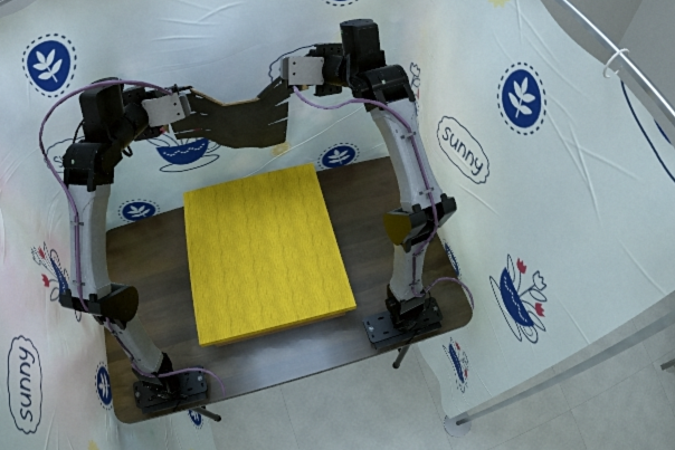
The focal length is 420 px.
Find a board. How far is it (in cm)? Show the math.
Pixel: (281, 248)
Edges: (190, 272), (335, 236)
Apparent size = √((335 − 190)² + (272 − 236)²) = 149 px
Actual size ≈ 38.8 cm
Distance from the camera = focal length × actual size ÷ apparent size = 420 × 38.8 ÷ 149 = 109.4 cm
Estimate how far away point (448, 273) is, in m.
1.184
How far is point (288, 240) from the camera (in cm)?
106.7
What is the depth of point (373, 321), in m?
1.062
